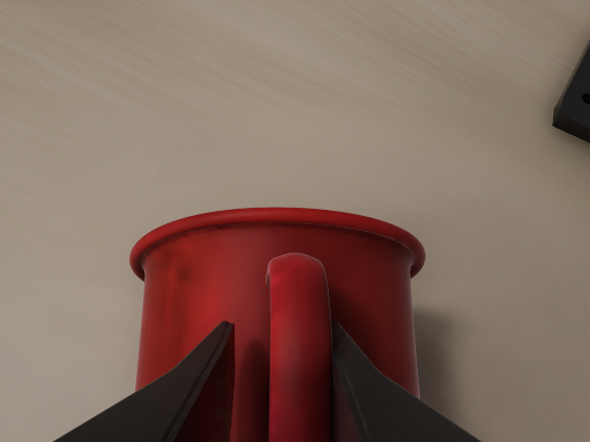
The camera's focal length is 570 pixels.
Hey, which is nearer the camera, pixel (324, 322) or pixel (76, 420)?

pixel (324, 322)

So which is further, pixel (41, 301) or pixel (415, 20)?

pixel (415, 20)

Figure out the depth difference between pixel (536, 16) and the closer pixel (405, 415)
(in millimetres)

209

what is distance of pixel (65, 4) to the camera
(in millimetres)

277

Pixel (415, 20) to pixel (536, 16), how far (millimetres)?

61

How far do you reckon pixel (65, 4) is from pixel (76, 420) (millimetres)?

193

